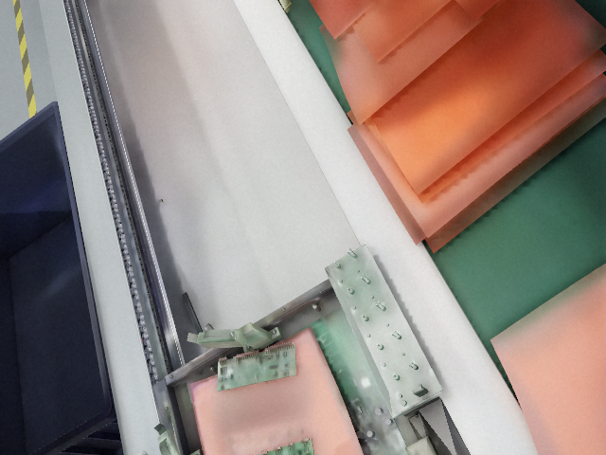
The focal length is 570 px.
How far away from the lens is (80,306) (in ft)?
3.586

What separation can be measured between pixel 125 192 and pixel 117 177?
2.6cm

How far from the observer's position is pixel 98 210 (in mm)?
823

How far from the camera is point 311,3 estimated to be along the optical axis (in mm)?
766

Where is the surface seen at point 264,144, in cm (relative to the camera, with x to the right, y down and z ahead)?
(-6.0, -13.0, 89.1)

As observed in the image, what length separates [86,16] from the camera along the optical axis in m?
1.148

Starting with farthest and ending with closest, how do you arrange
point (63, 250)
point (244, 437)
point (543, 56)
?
point (63, 250)
point (244, 437)
point (543, 56)

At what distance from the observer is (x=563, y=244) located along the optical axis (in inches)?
20.12

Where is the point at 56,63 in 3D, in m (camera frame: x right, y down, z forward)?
(-0.445, -0.296, 1.027)

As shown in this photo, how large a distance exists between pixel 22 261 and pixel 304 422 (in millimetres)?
899

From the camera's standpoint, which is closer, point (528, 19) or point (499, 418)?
point (499, 418)

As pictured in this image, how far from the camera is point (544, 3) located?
0.563 m

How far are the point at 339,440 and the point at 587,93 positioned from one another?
0.396 m

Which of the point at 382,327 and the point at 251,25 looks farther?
the point at 251,25

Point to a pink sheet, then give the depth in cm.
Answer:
(316, 409), 56.6 cm

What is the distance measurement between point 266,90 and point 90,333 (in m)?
0.551

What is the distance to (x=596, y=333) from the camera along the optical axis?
47.0 centimetres

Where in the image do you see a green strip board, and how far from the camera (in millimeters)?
(418, 374), 518 millimeters

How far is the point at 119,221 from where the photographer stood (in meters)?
0.815
